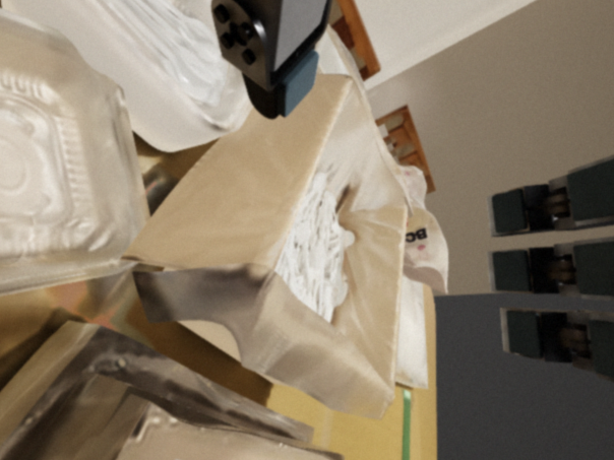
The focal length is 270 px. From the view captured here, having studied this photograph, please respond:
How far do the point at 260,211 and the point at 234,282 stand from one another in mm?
57

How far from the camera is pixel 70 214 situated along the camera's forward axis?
220 millimetres

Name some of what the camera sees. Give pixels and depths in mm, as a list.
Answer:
- large cardboard box (228, 189): 211 mm

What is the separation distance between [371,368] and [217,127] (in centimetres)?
24.7

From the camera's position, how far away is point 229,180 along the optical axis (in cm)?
21.8

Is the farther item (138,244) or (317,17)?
(138,244)

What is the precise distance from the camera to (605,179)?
0.372 ft

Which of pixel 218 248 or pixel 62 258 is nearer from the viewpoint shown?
pixel 218 248

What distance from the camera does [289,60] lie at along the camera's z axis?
99 mm

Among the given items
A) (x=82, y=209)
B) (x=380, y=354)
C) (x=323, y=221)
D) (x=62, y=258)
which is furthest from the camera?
(x=323, y=221)

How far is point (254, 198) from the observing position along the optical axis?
8.07 inches

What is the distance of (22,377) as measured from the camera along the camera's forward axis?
167 mm

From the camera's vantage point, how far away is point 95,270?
19.1 cm

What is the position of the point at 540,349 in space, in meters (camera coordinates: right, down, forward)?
(0.117, 0.060, 0.135)

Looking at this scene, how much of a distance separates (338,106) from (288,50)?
0.230m

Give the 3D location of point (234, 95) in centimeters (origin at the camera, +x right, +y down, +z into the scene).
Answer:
(-7.8, -14.3, 30.3)

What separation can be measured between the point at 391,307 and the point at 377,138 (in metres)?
0.228

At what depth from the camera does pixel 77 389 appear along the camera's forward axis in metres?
0.143
